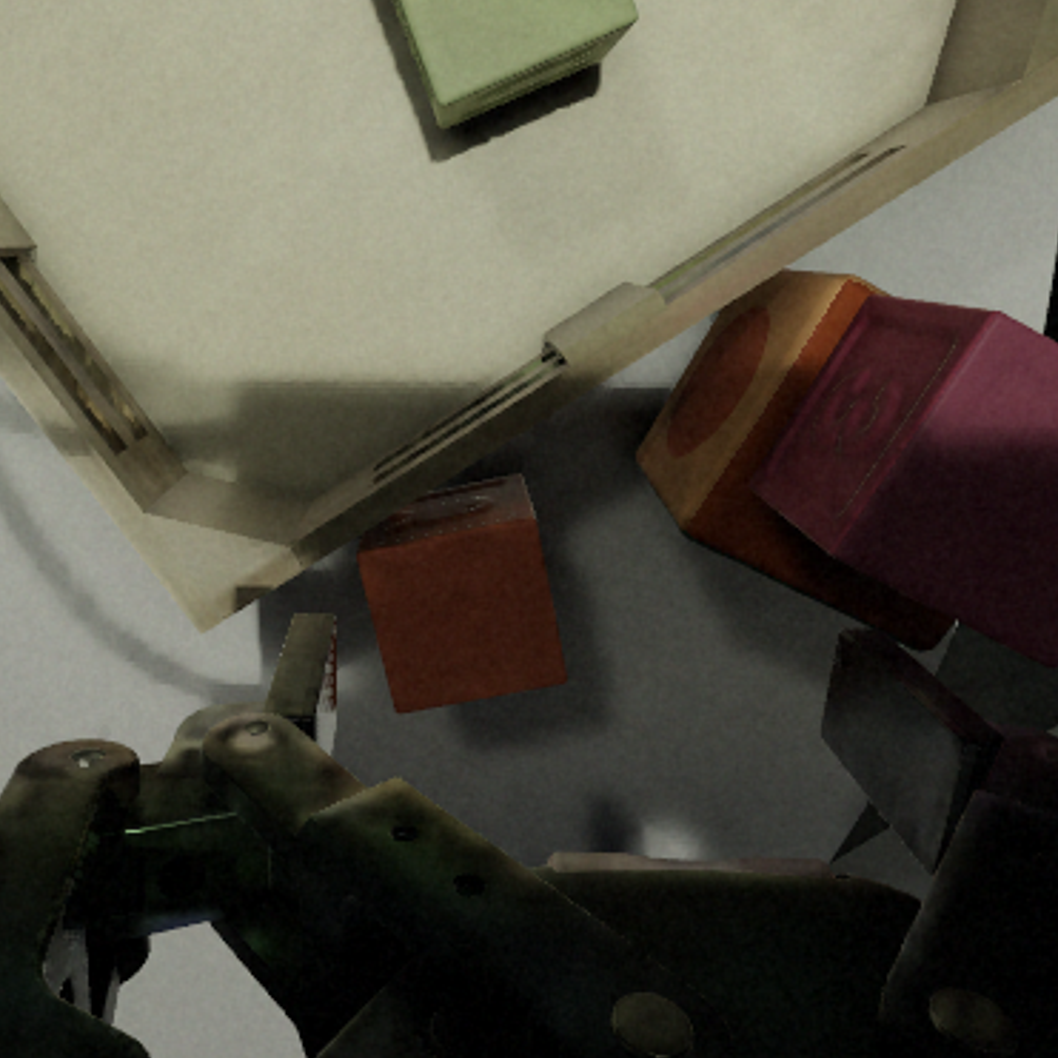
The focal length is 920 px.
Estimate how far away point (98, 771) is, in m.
0.10
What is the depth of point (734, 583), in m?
0.32
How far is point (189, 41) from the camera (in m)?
0.28
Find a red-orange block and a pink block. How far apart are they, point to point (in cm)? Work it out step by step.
Red-orange block: pixel (477, 580), depth ≈ 26.7 cm
Pink block: pixel (1053, 474), depth ≈ 17.2 cm
Difference across the image ≈ 10.5 cm
Depth difference = 26.7 - 17.2 = 9.5 cm
Straight-line distance = √(difference across the image² + depth difference²) = √(10.5² + 9.5²) = 14.2 cm
